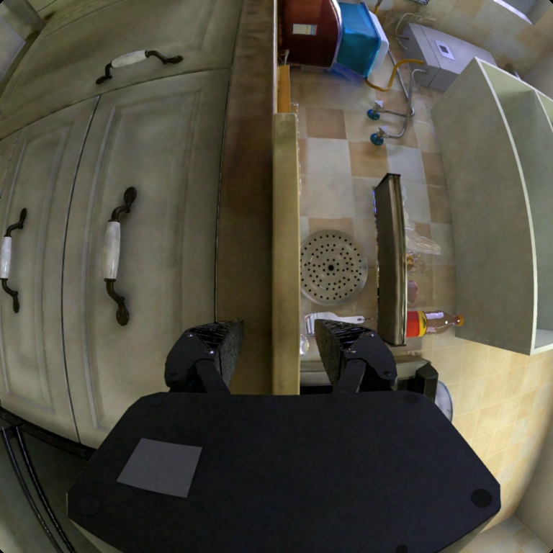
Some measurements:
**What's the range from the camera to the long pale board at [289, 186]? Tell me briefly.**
Depth: 6.4 inches.

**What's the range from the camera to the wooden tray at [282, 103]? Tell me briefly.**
Depth: 23.2 inches.

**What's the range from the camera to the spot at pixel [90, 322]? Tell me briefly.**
Depth: 9.9 inches.

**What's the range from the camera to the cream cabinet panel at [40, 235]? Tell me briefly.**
Depth: 10.2 inches.

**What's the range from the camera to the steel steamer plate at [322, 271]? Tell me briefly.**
Depth: 31.5 inches.

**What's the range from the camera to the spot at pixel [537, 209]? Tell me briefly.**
Depth: 25.3 inches.

